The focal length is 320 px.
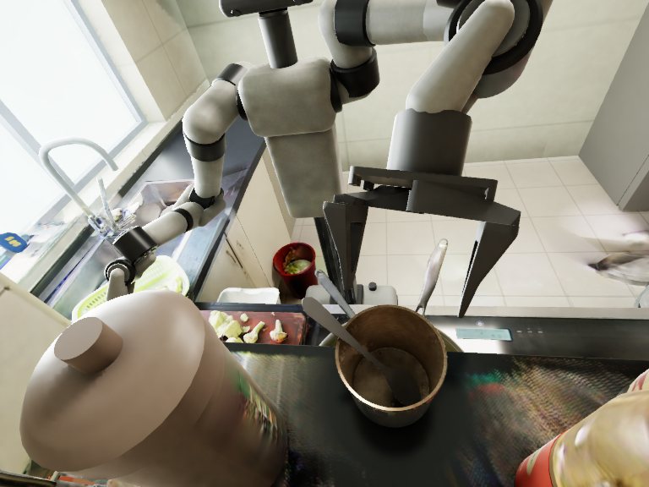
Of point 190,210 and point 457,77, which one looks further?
point 190,210

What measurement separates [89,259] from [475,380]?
1.425m

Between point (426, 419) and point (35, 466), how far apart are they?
2.524 ft

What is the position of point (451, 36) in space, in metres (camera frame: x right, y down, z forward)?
(0.086, -0.140, 0.217)

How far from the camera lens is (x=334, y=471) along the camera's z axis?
9.54 inches

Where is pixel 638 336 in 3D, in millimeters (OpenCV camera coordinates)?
(714, 211, 730)

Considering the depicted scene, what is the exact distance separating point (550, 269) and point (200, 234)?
5.930ft

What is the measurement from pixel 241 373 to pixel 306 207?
74.6 centimetres

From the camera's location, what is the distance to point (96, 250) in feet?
4.272

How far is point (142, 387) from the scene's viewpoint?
4.97 inches

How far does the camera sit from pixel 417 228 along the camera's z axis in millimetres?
2132

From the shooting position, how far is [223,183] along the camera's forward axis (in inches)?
57.11

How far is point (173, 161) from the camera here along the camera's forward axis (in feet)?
5.491

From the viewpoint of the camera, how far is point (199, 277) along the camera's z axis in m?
1.085

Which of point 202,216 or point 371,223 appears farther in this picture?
point 371,223

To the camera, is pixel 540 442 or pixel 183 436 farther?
pixel 540 442

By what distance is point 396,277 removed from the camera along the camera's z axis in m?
1.889
